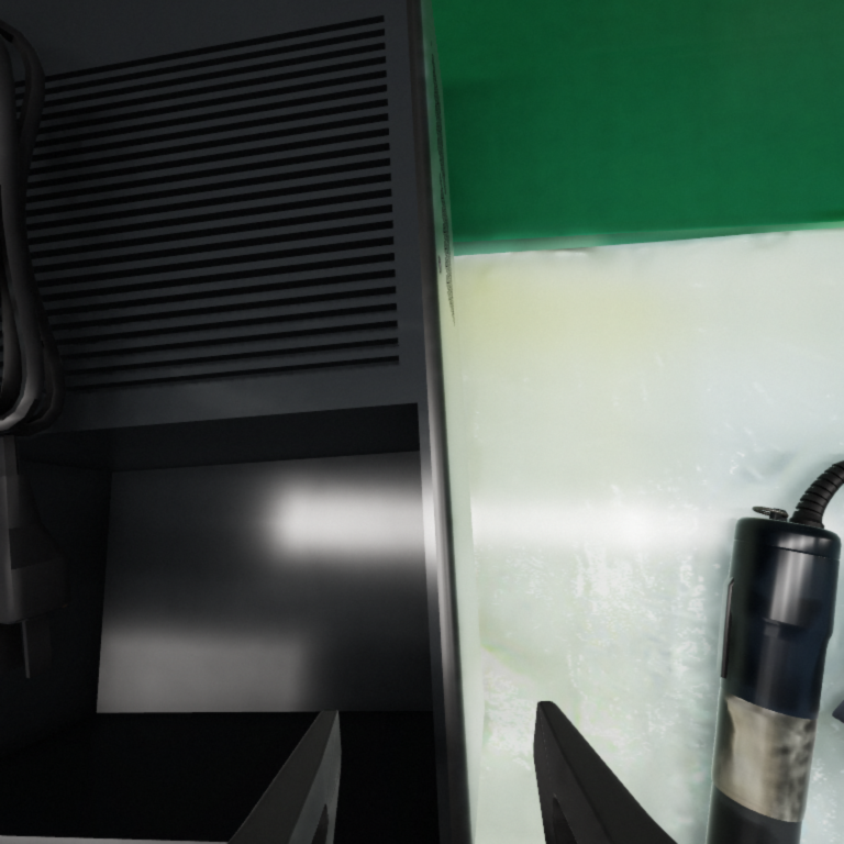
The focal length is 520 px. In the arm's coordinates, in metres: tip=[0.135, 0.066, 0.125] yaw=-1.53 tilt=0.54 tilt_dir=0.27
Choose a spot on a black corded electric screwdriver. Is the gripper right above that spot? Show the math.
Black corded electric screwdriver: pixel (765, 746)
Going straight down, the gripper lands at: (452, 673)
Error right in the image ≈ 0.121 m
Error up in the image ≈ -0.052 m
Image right, in the arm's axes = (cos(yaw), sin(yaw)) = (cos(-1.53), sin(-1.53)) = (0.041, -0.999)
Image up, in the arm's axes = (-sin(yaw), cos(yaw)) = (0.999, 0.041)
Move = error right × image right + error up × image up = 0.121 × (0.041, -0.999) + (-0.052) × (0.999, 0.041) = (-0.047, -0.123) m
Target = tip + move = (0.135, 0.066) + (-0.047, -0.123) = (0.088, -0.057) m
Distance to move = √((-0.047)² + (-0.123)²) = 0.132 m
Lined up (within 0.02 m)? 0.132 ≥ 0.02, so no
